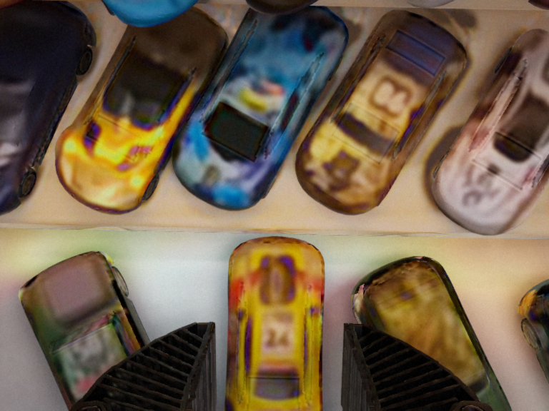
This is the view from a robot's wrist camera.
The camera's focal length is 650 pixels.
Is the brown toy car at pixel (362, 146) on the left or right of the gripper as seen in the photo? right
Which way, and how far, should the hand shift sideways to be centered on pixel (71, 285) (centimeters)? 6.4 cm to the left
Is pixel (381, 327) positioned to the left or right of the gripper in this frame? right
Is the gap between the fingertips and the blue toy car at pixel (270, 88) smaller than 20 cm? yes
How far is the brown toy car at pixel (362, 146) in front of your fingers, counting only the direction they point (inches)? 0.8 in
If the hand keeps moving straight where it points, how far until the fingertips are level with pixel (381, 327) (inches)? 0.3 in
